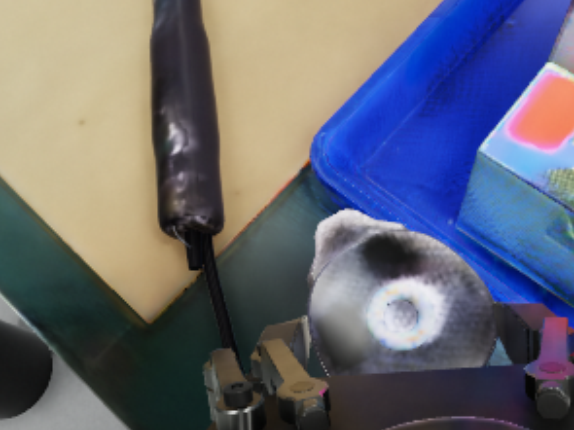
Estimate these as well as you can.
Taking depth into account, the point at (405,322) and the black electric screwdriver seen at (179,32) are 241 millimetres apart.
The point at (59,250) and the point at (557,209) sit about 284 millimetres from each other.
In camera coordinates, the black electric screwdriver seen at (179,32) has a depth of 368 millimetres.
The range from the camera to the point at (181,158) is 331 millimetres.
